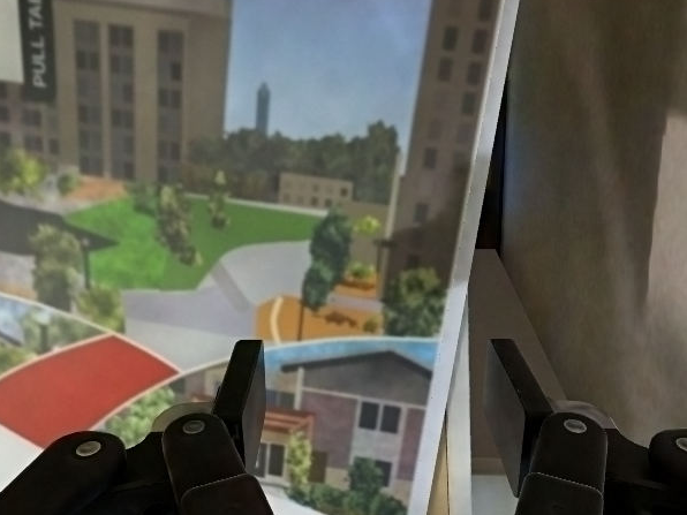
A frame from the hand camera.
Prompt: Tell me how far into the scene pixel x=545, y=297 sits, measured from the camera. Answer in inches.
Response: 20.5 inches.

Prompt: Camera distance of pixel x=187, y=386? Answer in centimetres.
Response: 21.0 centimetres.

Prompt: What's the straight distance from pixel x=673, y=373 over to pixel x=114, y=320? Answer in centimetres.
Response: 23.5 centimetres.

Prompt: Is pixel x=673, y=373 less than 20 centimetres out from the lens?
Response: No.

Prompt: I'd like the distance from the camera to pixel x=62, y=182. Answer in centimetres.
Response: 19.2 centimetres.

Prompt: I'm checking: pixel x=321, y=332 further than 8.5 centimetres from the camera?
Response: Yes.

